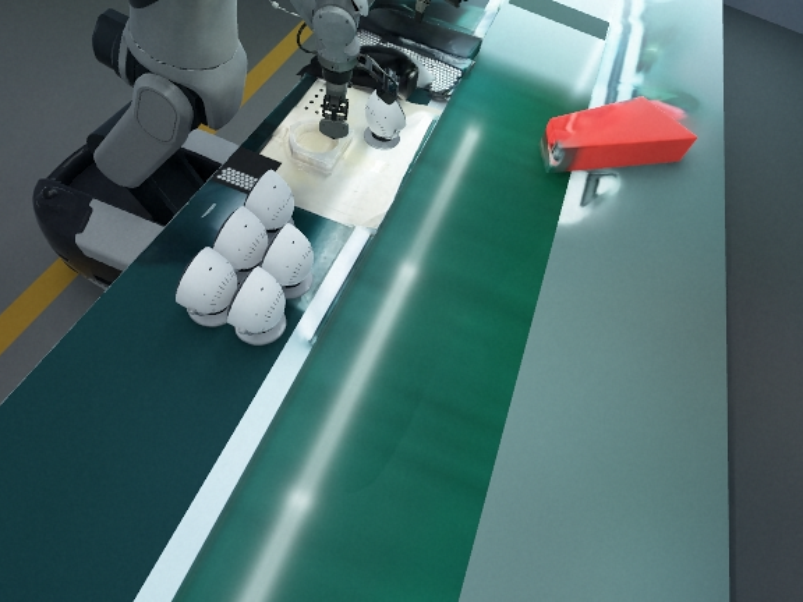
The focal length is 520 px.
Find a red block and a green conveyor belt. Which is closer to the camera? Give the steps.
Red block: pixel (646, 137), depth ≈ 145.9 cm
Green conveyor belt: pixel (343, 489), depth ≈ 87.6 cm
Depths: 87.6 < 145.9
Closer: green conveyor belt
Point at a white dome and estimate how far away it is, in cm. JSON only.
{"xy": [382, 134], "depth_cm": 130.2}
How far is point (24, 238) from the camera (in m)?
1.84
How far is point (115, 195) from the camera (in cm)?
172.2
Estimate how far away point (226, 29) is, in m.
1.12
